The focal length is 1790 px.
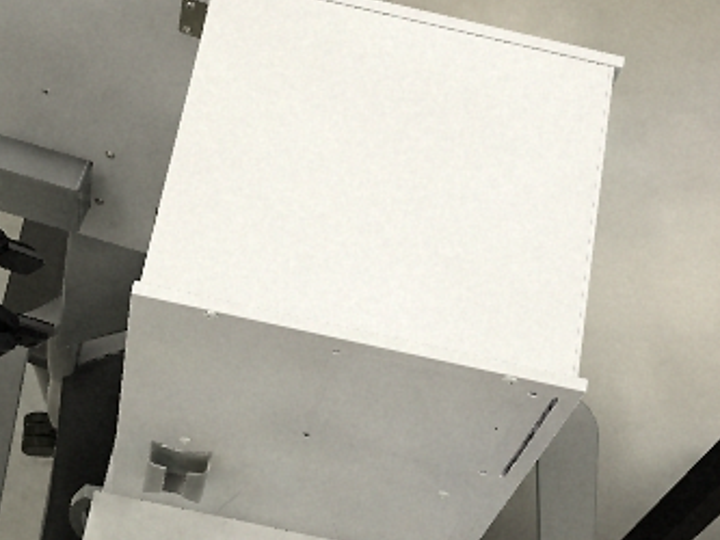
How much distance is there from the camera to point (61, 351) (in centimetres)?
183.0

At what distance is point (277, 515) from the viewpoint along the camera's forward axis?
4.678ft

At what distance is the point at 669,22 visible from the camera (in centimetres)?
280.5

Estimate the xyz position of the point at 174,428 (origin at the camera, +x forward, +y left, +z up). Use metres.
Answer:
(1.296, 0.134, -0.115)

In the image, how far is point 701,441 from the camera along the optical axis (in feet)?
8.238

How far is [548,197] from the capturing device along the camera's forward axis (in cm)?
118.4

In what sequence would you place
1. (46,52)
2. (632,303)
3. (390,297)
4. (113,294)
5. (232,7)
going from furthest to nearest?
(632,303) → (113,294) → (46,52) → (232,7) → (390,297)

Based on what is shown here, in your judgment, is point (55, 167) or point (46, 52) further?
point (55, 167)

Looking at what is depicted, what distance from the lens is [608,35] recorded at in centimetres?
277.8

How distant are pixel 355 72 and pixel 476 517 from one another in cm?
36.6

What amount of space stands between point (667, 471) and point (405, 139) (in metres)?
1.405

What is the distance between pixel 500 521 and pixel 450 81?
129.9 centimetres

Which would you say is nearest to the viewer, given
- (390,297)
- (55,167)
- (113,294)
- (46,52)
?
(390,297)

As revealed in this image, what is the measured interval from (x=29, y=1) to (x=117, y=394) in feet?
2.296

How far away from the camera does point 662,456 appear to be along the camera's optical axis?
2.493 meters

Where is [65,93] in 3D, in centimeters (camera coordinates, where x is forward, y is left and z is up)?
(142.6, 23.4, 14.0)

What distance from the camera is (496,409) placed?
1.171 metres

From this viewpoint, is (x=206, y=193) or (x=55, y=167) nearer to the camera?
(x=206, y=193)

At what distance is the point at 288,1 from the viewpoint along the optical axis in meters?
1.219

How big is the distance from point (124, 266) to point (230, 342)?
1.961 ft

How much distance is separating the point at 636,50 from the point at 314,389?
1.700 metres

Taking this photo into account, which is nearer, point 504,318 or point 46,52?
point 504,318

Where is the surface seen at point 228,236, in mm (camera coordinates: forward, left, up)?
(1134, 83, 21)
